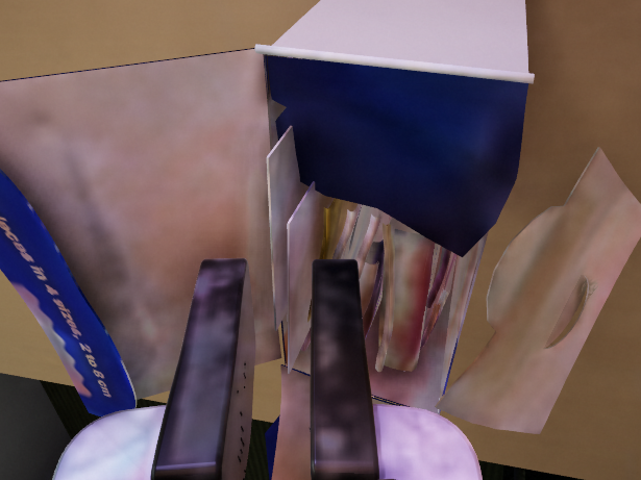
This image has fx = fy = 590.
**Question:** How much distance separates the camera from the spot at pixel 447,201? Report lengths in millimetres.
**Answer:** 90

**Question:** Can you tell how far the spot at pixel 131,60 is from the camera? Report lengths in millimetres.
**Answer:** 209

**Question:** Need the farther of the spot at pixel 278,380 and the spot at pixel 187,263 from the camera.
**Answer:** spot at pixel 278,380

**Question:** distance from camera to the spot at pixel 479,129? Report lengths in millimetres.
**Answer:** 80

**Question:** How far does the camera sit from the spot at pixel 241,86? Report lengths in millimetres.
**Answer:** 84

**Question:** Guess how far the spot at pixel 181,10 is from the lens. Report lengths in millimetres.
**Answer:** 192

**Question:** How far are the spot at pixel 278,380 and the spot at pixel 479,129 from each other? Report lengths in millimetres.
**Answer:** 233

